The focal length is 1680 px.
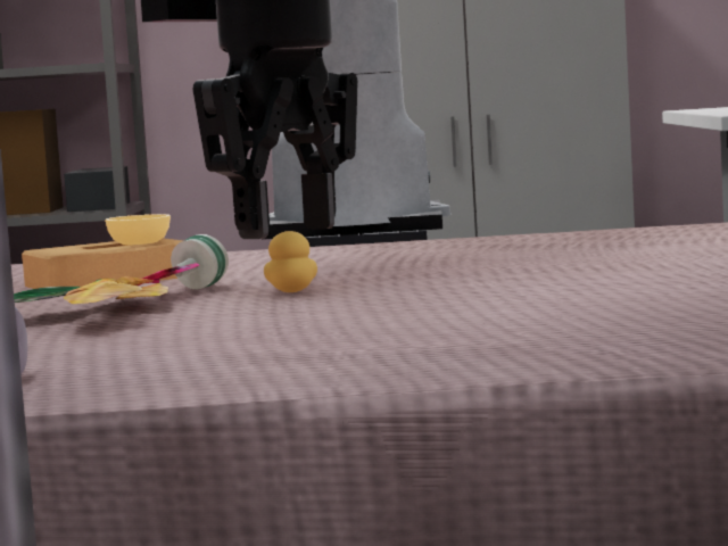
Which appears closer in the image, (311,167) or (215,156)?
(215,156)

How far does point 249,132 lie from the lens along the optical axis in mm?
1088

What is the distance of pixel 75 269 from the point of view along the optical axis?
1.22 meters

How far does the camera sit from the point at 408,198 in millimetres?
1593

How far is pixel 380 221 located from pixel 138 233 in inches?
14.22

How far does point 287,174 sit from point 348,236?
9.2 cm

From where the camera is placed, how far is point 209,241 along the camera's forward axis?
1172 mm

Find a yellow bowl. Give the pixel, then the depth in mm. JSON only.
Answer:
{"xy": [146, 229], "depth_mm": 1260}

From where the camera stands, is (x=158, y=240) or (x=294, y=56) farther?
(x=158, y=240)

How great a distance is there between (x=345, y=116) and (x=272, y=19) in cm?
10.5

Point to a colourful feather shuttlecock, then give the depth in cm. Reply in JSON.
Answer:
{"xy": [206, 261], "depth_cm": 116.4}

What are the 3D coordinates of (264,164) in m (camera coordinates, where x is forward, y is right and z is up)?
(1.085, -0.064, 0.070)

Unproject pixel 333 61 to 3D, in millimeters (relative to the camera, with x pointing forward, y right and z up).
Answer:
(1565, -28, 196)

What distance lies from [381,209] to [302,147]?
435 millimetres

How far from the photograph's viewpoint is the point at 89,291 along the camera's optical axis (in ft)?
3.33

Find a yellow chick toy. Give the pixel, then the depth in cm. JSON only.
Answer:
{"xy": [283, 253], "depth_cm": 111.1}

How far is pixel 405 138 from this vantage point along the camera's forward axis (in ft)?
5.24

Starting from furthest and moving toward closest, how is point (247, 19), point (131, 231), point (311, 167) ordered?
point (131, 231) → point (311, 167) → point (247, 19)

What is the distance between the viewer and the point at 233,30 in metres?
1.08

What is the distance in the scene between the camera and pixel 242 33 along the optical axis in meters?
1.08
